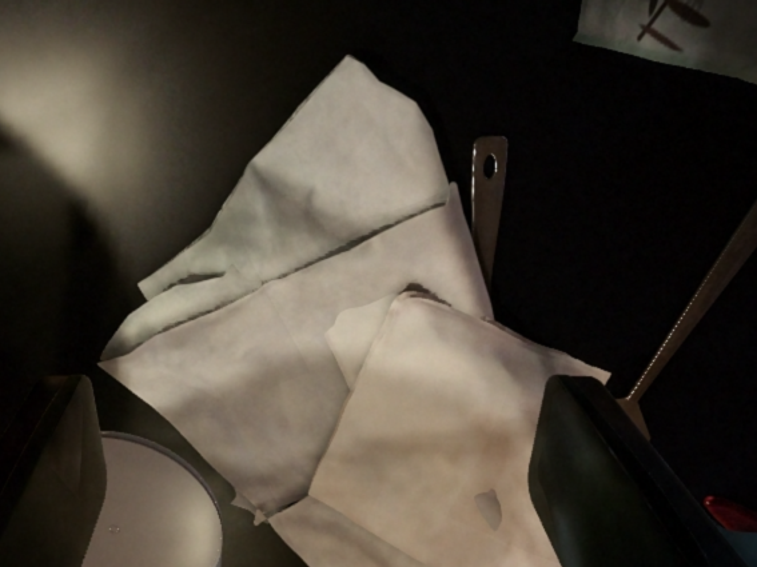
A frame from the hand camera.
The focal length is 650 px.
**Determine the left-right offset of the white towels at 363,207 from the fingertips. [millimetres]**
right by 38

**Along the direction of approach, how far does the white towels at 363,207 lie ahead of the tips (millimetres)?**
270

**What's the along-axis gap between the gripper tips and the metal utensil at 483,239 (millimetres)?**
276

**Say which of the slotted metal utensil at 734,256 and point 79,178 is closer to the gripper's fingertips.**
point 79,178

**so is the metal utensil at 483,239 left of the tool tip or what**
no

**how far forward along the tool axis is point 661,310 relative to the finger tips
[millimetres]**
277

